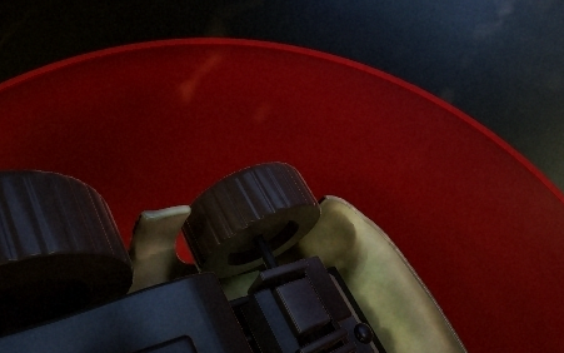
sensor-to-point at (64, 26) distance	0.132 m
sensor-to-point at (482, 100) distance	0.125 m
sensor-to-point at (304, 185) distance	0.080 m
